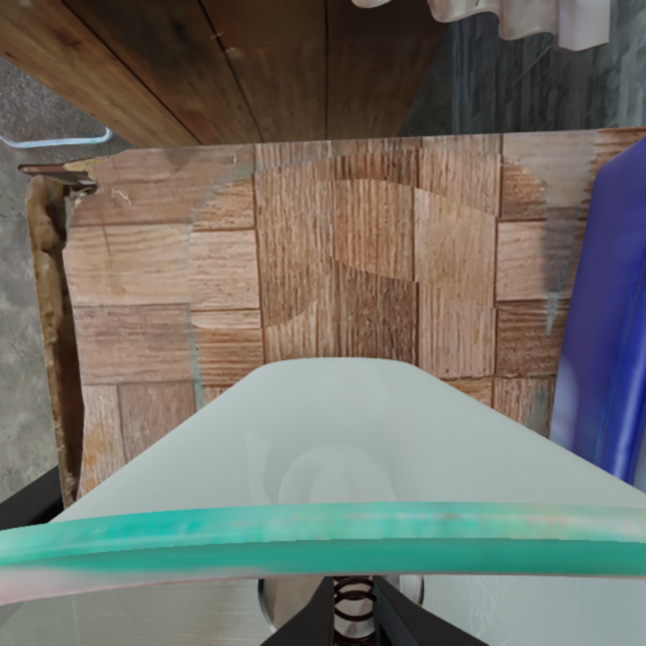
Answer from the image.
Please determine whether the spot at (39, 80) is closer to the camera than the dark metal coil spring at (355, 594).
No
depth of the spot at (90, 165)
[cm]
19.6 centimetres
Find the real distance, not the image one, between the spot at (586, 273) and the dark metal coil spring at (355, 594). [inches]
8.0 inches
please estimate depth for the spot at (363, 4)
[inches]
10.1 inches
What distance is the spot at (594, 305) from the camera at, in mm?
177 millimetres
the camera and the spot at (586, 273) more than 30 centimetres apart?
No
